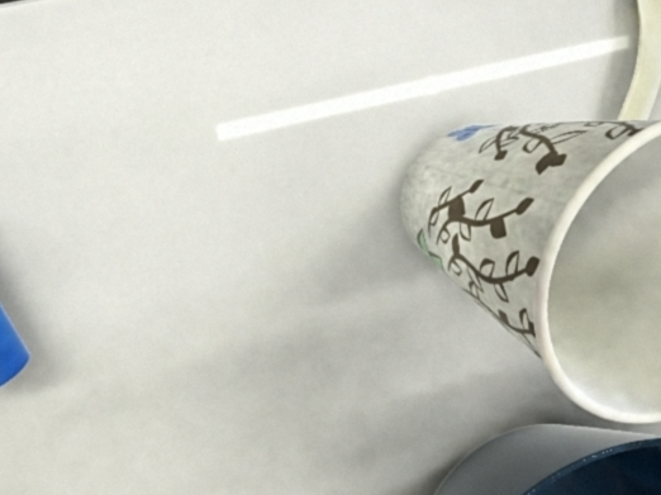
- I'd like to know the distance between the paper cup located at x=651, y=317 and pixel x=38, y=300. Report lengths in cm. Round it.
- 22 cm
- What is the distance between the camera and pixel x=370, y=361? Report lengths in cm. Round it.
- 31 cm
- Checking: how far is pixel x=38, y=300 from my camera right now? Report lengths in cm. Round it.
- 26 cm
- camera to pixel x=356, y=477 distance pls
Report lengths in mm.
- 329 mm
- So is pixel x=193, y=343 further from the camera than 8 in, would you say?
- yes
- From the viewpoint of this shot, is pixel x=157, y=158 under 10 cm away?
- no
